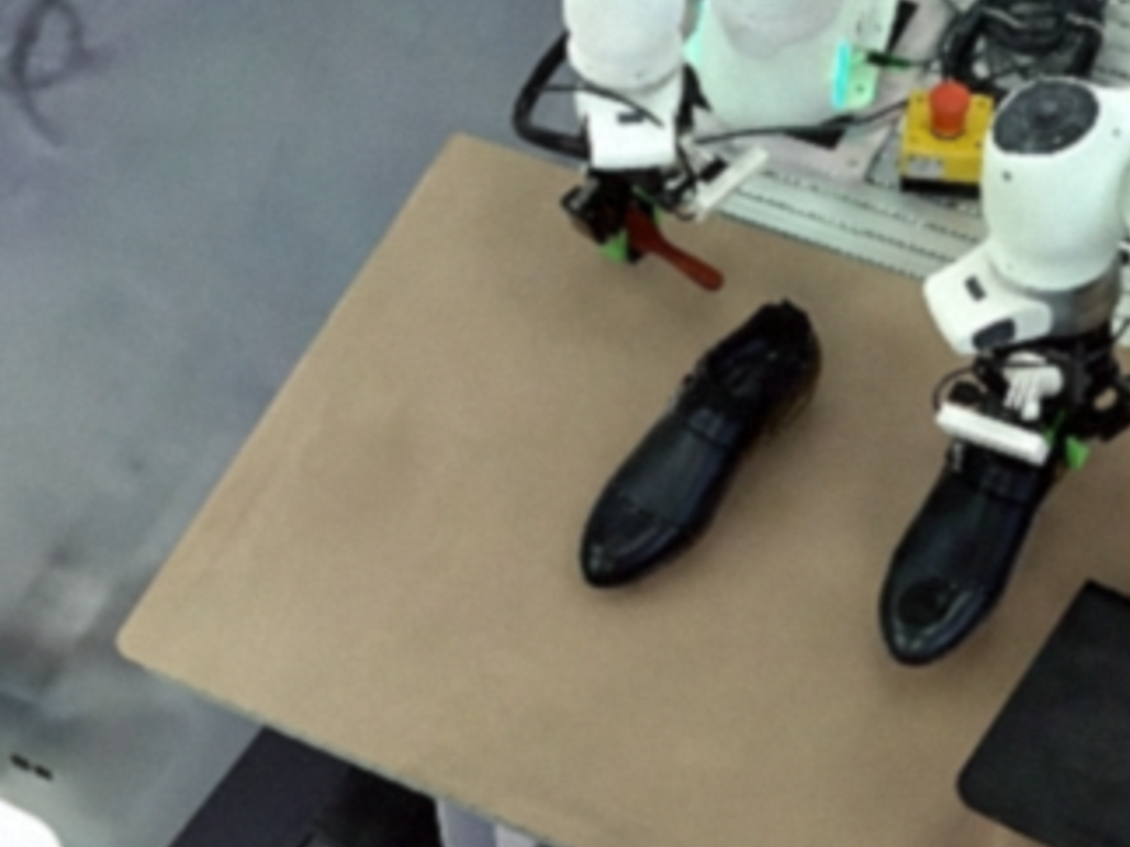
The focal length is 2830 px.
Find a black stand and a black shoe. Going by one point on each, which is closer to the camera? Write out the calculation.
Black stand: at (1107, 729), depth ≈ 196.4 cm
Black shoe: at (767, 379), depth ≈ 226.8 cm
Depths: 196.4 < 226.8
Closer: black stand
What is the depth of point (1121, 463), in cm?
221.2
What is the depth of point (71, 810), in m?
3.16
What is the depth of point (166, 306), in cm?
360.6
